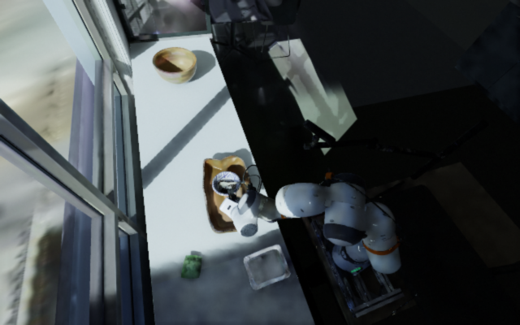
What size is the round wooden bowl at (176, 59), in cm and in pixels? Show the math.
Real size: about 28.3 cm
Opposite edges: (153, 65), (196, 65)
Size in pixels = 196 - 153 = 43 px
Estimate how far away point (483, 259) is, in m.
1.322
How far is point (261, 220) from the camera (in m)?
1.298
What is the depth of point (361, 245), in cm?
101.2
